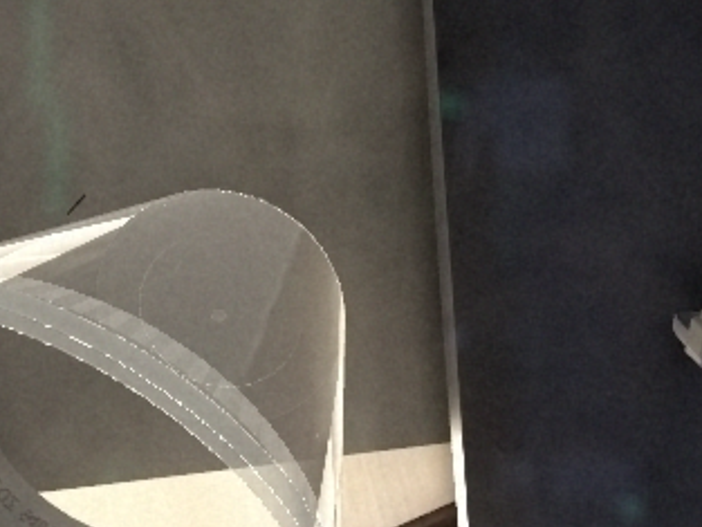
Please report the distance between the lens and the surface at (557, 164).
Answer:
0.174 m
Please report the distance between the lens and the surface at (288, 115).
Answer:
0.207 m
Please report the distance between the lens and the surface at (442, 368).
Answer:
0.226 m
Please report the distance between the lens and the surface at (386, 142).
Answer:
0.207 m
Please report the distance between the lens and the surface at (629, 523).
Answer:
0.202 m
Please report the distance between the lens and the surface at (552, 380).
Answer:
0.191 m
